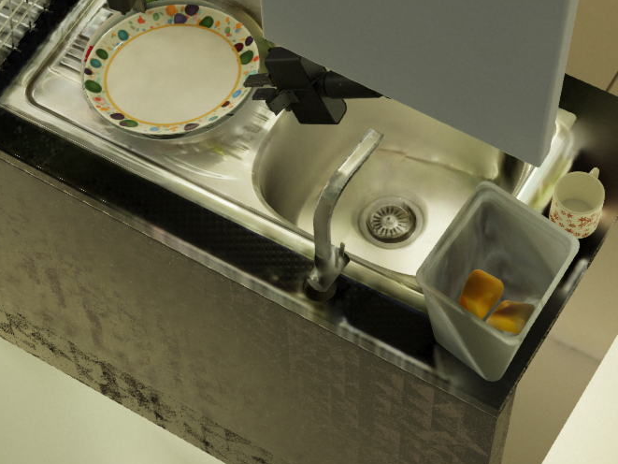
Kindly provide the distance between the cream plate near <153, 66> and the cream mug near <578, 210>. Answer in m. No need to be exact.
about 0.8 metres
Measure the width of the cream plate near <153, 66> from the image. Answer in m. No need to be exact.
about 0.3 metres
Next, the distance between the tap spout near <360, 153> and the metal tap near <323, 285>. Answer in m. No need to be exact.
about 0.2 metres
